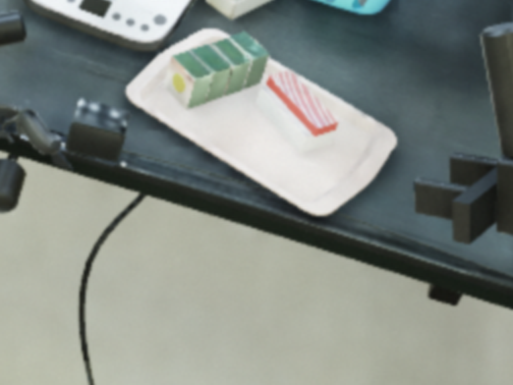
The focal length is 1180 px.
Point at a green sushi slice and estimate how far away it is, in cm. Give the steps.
Position in the image: (224, 68)
Endpoints: (206, 45), (222, 97)
Size in pixels = √((222 - 206)² + (97 - 45)²) = 54 px
Actual size ≈ 5.0 cm
Depth = focal length · actual size / size in pixels = 1180 · 5.0 / 54 = 109.3 cm
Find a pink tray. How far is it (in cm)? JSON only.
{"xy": [357, 166], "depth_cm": 104.6}
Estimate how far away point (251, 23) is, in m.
1.185
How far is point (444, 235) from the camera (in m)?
1.010
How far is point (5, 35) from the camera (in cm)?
87.6
